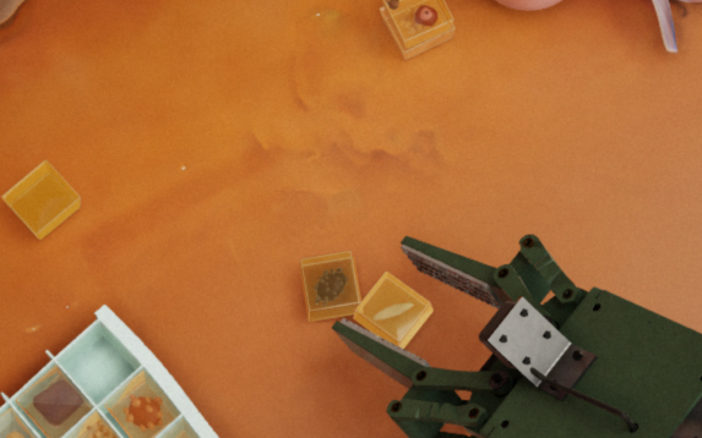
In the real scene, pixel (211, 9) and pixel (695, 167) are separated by 0.3 meters, point to point.
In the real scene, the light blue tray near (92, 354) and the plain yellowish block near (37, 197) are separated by 0.1 meters, point to point.
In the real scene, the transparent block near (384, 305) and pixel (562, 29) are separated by 0.2 meters, point to point.
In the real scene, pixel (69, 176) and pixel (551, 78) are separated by 0.3 meters, point to point.
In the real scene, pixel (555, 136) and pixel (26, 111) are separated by 0.3 meters, point to point.
